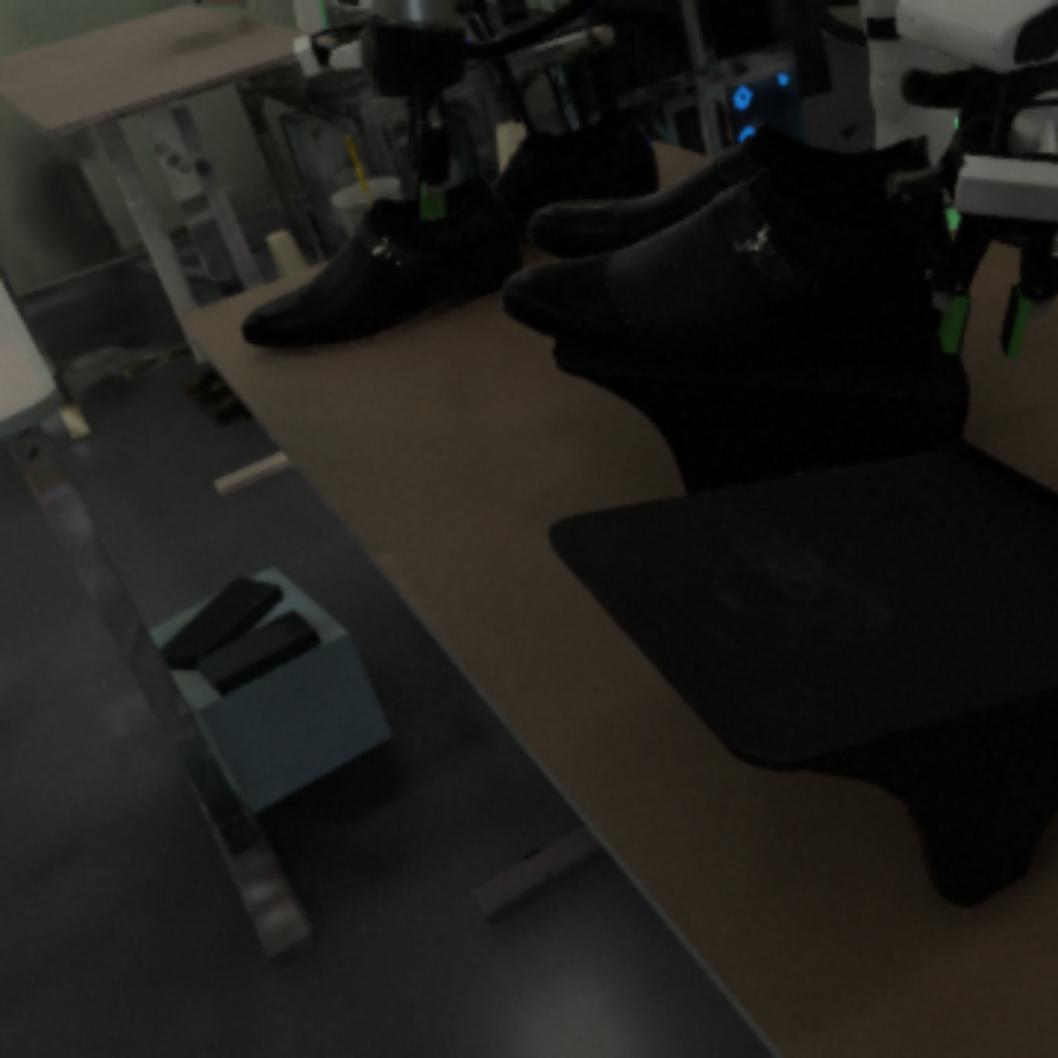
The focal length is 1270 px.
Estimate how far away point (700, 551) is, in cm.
58.2
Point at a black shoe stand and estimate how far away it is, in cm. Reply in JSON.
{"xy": [959, 645], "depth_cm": 51.6}
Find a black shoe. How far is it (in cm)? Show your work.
Position in the image: (395, 254)
Edge pixels: (252, 310), (513, 218)
Span in pixels = √((513 − 252)² + (310 − 218)²) = 277 px
Real span ≈ 26.1 cm
Distance from the camera = focal length × real span / span in pixels = 1270 × 26.1 / 277 = 119.7 cm
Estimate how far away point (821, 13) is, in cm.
147.6
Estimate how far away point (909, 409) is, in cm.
75.2
